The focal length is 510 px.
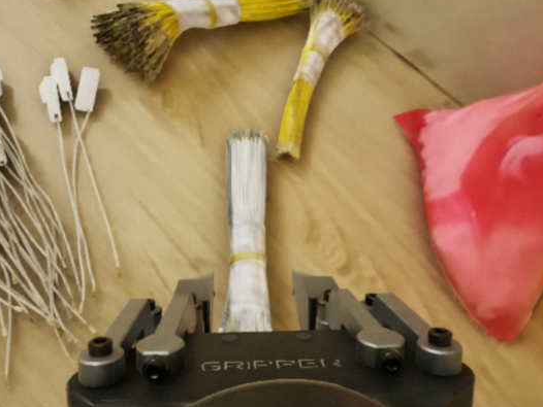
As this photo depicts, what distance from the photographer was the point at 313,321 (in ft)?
0.57

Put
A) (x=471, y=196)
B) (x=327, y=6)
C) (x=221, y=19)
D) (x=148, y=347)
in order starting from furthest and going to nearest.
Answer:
1. (x=327, y=6)
2. (x=221, y=19)
3. (x=471, y=196)
4. (x=148, y=347)

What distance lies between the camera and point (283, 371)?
117 mm

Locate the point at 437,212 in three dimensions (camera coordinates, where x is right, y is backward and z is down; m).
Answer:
(0.095, -0.296, 0.005)

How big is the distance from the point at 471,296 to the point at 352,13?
20.1 centimetres

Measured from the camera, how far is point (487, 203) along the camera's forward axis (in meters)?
0.27

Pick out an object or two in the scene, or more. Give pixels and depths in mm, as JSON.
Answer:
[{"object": "red plastic bag", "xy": [479, 172], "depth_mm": 271}]

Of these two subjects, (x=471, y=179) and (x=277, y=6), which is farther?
(x=277, y=6)

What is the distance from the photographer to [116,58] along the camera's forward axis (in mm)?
326

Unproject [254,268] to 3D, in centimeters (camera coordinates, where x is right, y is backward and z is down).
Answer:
(-0.8, -24.9, 3.2)

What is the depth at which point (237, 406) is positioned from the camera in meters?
0.08

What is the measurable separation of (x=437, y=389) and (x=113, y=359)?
0.07 m

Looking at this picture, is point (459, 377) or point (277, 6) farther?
point (277, 6)

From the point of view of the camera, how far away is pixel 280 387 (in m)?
0.09

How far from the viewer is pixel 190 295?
151 millimetres

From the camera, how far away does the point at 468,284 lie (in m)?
0.28

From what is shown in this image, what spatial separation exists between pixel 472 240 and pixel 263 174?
0.12 m

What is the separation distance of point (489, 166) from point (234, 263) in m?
0.14
